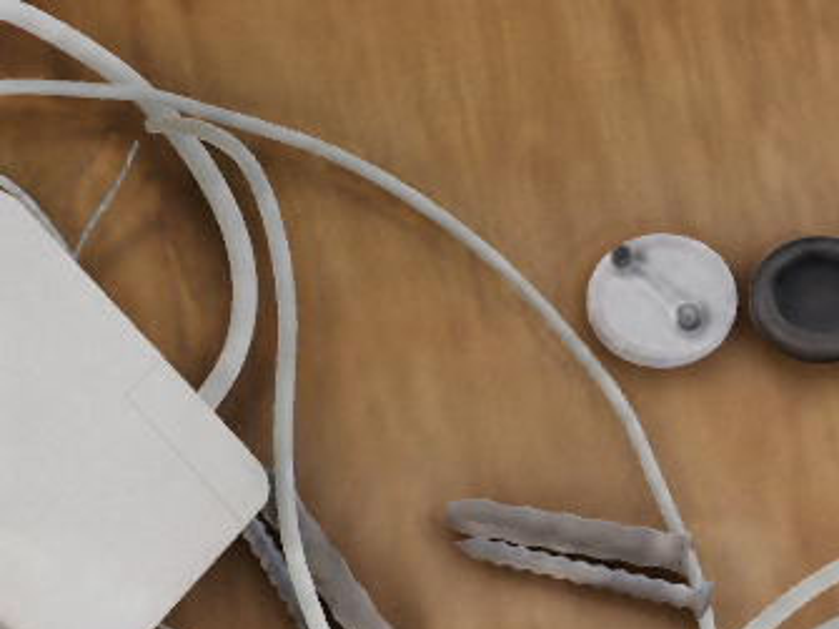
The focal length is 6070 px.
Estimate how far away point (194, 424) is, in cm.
104.0
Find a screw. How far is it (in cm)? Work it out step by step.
Pixel: (557, 565)
Edges: (468, 555), (710, 602)
Span in the image = √((710 - 468)² + (602 - 555)²) = 247 px
Real span ≈ 4.4 cm
Distance = focal length × real span / span in the image = 6070 × 4.4 / 247 = 108.1 cm
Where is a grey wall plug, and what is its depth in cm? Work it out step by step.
Pixel: (549, 535)
Edges: (446, 513), (688, 555)
Span in the image = √((688 - 446)² + (555 - 513)²) = 246 px
Real span ≈ 4.3 cm
Distance = focal length × real span / span in the image = 6070 × 4.3 / 246 = 106.1 cm
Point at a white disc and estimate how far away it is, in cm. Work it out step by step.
Pixel: (672, 276)
Edges: (586, 300), (735, 300)
Span in the image = 735 - 586 = 149 px
Real span ≈ 2.7 cm
Distance = focal length × real span / span in the image = 6070 × 2.7 / 149 = 110.0 cm
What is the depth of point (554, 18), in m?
1.122
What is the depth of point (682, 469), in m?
1.072
